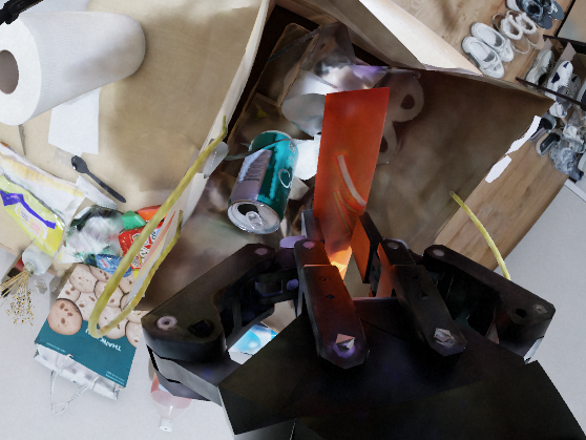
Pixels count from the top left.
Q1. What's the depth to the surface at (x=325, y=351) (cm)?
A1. ~6.9 cm

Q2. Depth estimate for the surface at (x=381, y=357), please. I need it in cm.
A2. ~7.4 cm

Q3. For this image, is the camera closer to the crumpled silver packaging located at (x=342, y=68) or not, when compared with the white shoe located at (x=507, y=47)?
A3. yep

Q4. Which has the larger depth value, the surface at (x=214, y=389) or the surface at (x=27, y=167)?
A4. the surface at (x=27, y=167)

